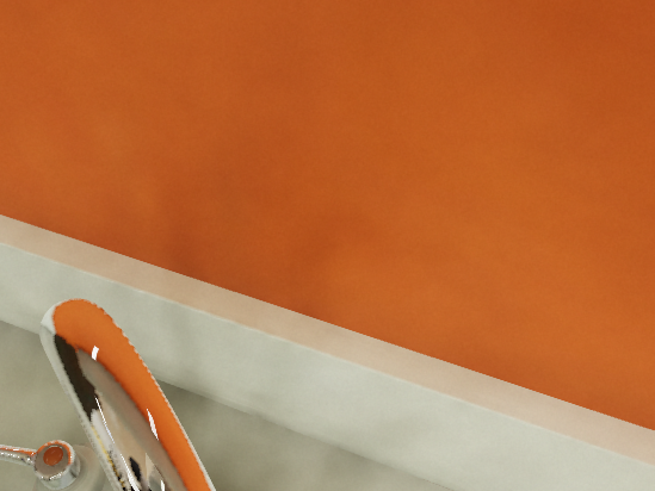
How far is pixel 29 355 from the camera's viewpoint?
36.4 cm

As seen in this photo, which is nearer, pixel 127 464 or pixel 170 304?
pixel 127 464

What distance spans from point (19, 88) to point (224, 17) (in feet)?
0.381

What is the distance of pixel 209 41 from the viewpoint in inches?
7.51

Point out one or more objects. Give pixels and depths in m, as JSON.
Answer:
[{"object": "faucet spout", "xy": [117, 397], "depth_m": 0.103}, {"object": "faucet handle", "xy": [54, 460], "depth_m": 0.257}]

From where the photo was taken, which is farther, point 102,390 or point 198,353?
point 198,353

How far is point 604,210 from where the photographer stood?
194mm

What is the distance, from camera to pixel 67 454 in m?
0.261

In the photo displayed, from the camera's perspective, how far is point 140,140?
23.4 cm

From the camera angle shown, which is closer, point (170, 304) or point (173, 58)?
point (173, 58)

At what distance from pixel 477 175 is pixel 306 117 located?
65mm

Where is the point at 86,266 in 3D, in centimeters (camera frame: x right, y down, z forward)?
(-13.8, 1.2, 29.5)

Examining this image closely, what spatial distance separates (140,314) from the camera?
1.004 feet

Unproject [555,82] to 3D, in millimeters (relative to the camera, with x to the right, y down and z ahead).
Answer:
(65, -47, 169)

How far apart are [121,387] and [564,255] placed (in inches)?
6.69

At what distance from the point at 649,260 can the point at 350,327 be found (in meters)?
0.135

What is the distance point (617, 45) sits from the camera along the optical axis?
158 millimetres

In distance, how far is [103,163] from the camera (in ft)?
0.829
